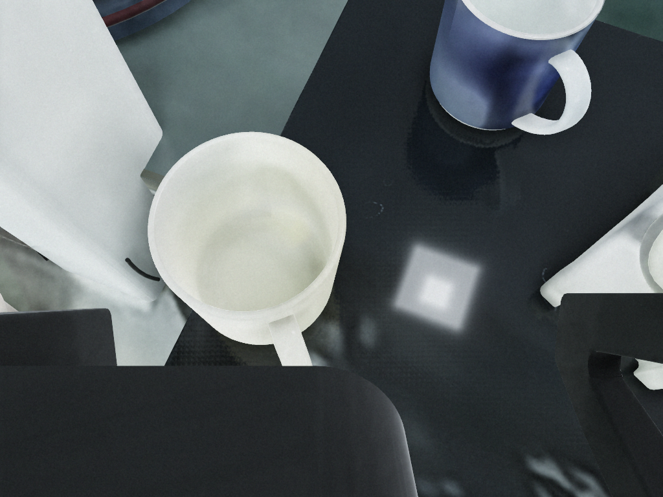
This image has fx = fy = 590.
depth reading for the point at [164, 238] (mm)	267
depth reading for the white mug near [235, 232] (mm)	342
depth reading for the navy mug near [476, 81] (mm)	327
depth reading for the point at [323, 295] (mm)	274
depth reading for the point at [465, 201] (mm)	361
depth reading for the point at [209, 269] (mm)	335
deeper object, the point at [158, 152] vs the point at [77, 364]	point at [158, 152]
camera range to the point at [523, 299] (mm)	341
